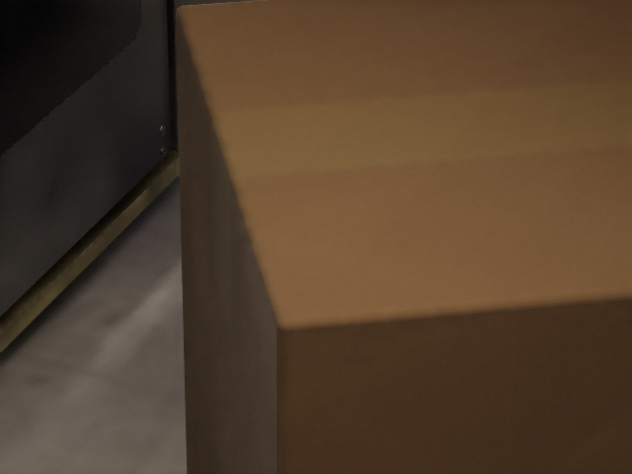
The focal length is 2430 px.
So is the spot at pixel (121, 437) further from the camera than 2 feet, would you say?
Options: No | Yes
Yes

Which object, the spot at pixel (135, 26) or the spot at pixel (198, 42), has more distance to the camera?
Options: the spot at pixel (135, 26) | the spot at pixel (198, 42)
the spot at pixel (135, 26)

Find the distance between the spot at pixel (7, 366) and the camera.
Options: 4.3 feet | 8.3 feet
4.3 feet

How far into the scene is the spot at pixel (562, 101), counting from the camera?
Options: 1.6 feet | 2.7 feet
2.7 feet

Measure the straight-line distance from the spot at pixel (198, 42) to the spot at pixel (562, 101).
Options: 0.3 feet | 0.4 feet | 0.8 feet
0.4 feet

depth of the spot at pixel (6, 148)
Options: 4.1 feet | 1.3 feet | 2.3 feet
4.1 feet

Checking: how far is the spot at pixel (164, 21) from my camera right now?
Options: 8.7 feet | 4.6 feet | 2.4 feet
4.6 feet

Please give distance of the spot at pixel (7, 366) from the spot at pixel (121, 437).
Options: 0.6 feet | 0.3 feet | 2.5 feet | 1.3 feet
0.3 feet

